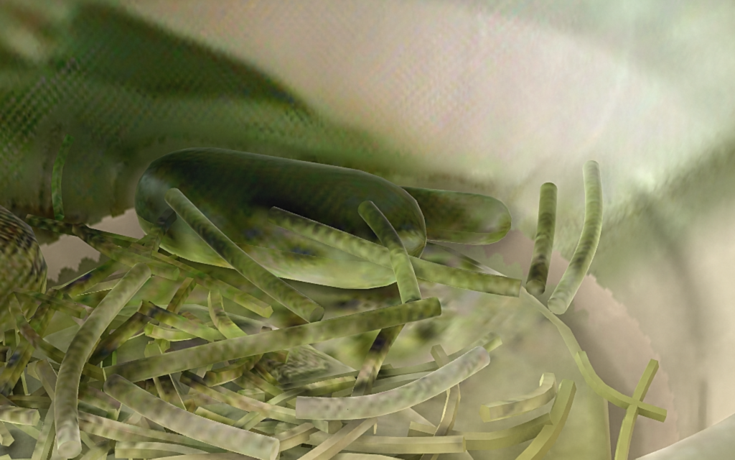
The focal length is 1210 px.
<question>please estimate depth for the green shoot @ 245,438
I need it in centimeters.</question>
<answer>30.6 cm.</answer>
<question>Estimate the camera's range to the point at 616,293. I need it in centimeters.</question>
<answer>43.2 cm.</answer>
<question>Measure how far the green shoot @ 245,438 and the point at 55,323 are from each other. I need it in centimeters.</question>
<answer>14.5 cm.</answer>
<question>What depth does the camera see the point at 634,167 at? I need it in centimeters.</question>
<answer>43.1 cm.</answer>
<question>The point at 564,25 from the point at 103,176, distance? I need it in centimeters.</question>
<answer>18.6 cm.</answer>
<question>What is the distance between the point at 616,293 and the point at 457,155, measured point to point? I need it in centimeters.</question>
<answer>8.9 cm.</answer>
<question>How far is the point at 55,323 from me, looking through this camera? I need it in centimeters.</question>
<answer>42.5 cm.</answer>
